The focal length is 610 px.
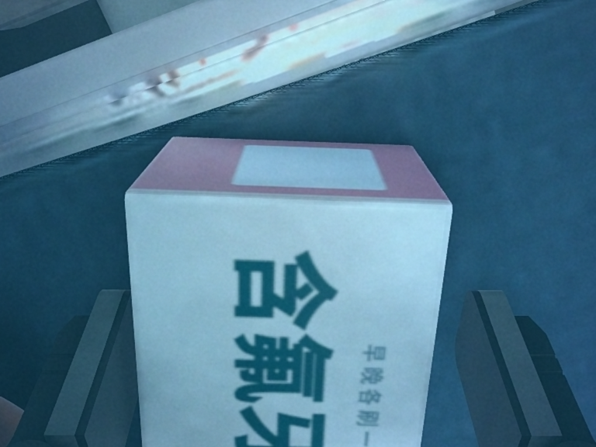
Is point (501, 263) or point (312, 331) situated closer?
point (312, 331)

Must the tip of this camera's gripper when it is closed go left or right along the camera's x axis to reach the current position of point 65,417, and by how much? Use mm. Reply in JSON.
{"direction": "left", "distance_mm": 39}

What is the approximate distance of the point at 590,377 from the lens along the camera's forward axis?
0.171 meters

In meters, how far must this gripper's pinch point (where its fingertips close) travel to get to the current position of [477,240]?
0.052

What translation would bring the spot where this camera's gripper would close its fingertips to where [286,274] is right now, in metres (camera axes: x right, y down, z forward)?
(-0.003, -0.011, -0.024)

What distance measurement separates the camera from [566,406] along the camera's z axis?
0.355 feet

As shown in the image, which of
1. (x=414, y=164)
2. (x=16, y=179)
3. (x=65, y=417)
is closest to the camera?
(x=65, y=417)

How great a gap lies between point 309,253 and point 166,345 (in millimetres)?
34

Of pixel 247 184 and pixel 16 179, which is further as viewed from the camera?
pixel 16 179

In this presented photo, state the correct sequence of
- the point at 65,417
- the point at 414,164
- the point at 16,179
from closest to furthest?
1. the point at 65,417
2. the point at 414,164
3. the point at 16,179

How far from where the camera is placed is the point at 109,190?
0.497ft

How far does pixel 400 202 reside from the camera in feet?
0.350

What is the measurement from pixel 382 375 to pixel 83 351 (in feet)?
0.187

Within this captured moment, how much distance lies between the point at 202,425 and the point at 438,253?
59mm

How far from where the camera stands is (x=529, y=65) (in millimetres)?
140

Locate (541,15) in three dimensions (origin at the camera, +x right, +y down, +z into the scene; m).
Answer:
(0.055, -0.048, 0.139)

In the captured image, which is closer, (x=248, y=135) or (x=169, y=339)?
(x=169, y=339)

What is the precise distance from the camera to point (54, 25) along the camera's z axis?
0.533 m

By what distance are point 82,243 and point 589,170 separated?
0.128 metres

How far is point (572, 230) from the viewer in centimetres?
15.5

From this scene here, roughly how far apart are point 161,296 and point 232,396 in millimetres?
25

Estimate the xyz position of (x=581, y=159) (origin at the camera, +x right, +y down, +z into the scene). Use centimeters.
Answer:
(6.9, -1.6, 14.8)

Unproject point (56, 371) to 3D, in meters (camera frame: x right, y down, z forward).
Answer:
(-0.045, 0.028, 0.115)

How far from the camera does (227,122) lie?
5.82 inches

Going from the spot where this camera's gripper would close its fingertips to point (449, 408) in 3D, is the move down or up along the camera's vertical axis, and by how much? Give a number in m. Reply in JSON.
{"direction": "down", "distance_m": 0.032}

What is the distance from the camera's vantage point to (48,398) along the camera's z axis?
11.0 cm

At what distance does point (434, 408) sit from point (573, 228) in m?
0.064
